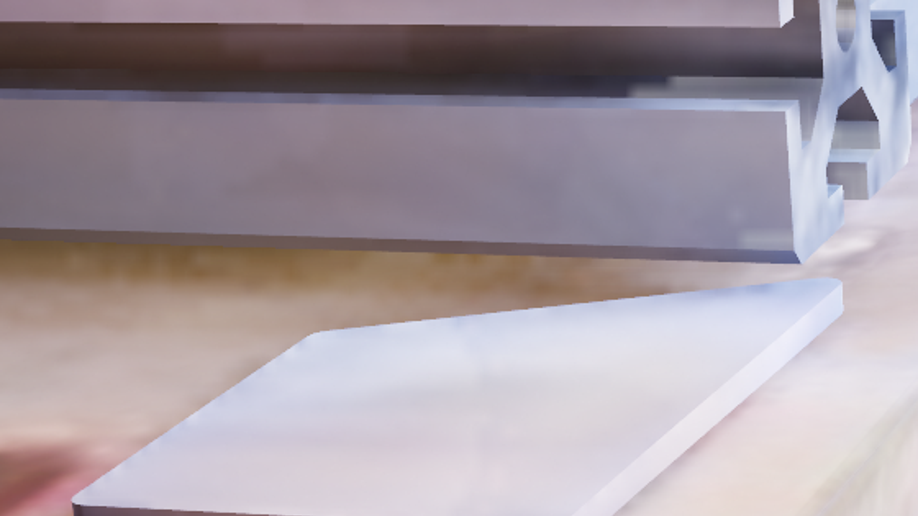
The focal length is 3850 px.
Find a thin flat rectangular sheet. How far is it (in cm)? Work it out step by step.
Location: (545, 400)
Endpoints: (93, 482), (725, 414)
Size in pixels = sqrt((725 - 93)^2 + (482 - 414)^2) = 636 px
Real size: about 5.7 cm
Distance from the camera = focal length * real size / size in pixels = 3850 * 5.7 / 636 = 34.5 cm
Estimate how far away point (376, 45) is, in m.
0.40
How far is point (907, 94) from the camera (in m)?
0.41
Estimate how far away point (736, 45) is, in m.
0.38
